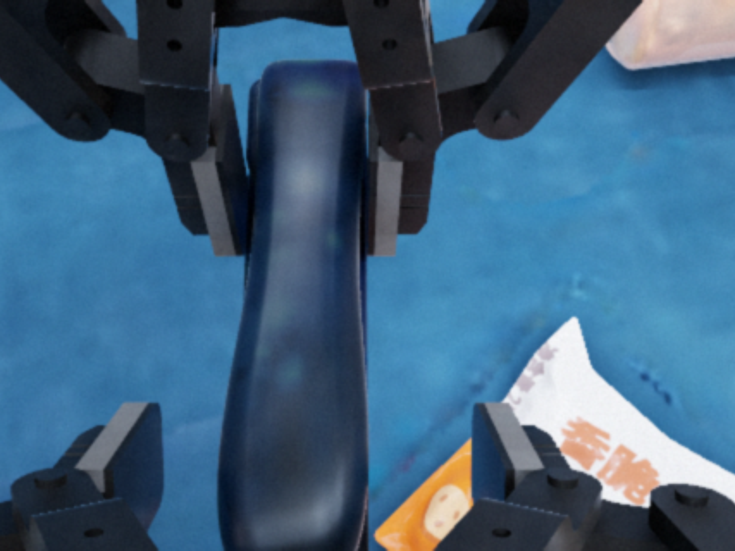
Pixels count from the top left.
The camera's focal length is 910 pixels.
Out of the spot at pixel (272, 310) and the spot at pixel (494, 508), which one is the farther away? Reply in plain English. I think the spot at pixel (272, 310).
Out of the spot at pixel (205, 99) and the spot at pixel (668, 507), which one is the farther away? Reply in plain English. I think the spot at pixel (205, 99).
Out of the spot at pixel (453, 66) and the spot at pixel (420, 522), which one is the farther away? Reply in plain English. I think the spot at pixel (420, 522).
